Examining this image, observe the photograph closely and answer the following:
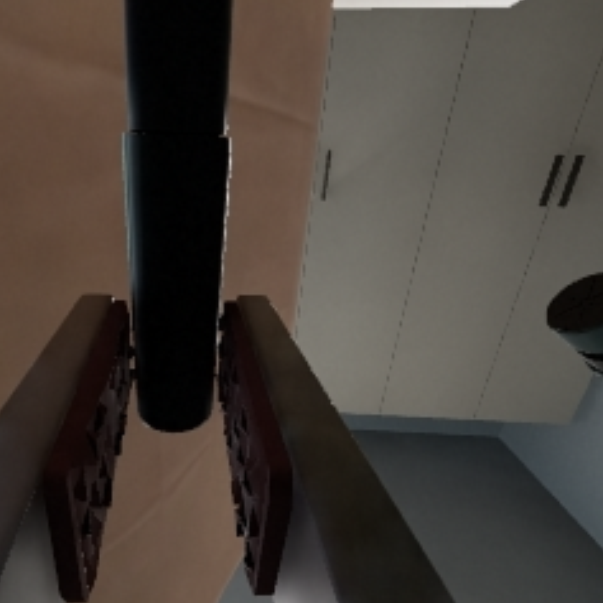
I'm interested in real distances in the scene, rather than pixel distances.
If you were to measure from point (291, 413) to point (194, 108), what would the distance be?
0.125 ft

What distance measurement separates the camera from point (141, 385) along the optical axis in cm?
6.2

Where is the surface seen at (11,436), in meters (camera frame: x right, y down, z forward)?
(-0.025, 0.012, 0.029)

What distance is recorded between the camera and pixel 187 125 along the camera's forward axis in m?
0.051

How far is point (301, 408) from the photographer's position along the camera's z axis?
0.041 m

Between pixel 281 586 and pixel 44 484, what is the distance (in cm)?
2.3

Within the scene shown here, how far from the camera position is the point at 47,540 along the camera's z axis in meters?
0.027

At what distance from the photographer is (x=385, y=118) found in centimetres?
187.7

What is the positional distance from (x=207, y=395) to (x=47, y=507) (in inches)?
1.55

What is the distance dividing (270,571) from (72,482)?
20mm

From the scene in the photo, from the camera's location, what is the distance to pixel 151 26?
47 mm

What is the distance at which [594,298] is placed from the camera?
0.483m

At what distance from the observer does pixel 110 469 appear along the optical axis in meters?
0.044

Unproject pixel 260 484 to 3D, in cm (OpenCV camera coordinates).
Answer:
(-0.5, 1.6, 3.4)
